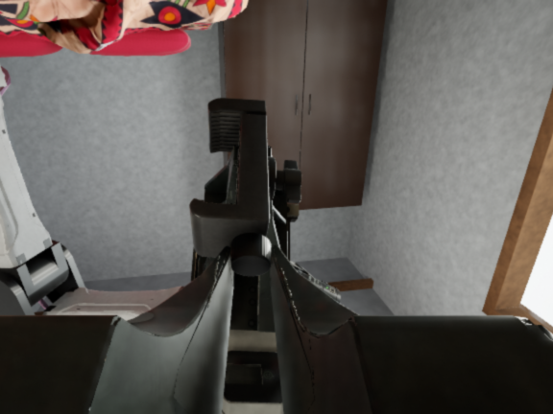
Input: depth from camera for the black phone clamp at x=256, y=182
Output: about 148 mm
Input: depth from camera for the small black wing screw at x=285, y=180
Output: about 167 mm
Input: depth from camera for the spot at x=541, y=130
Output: about 1579 mm
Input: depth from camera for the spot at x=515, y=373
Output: about 33 mm
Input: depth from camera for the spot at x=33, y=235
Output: about 383 mm
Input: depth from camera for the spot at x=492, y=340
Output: about 34 mm
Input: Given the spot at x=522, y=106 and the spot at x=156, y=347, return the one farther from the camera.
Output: the spot at x=522, y=106
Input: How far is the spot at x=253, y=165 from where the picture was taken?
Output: about 155 mm
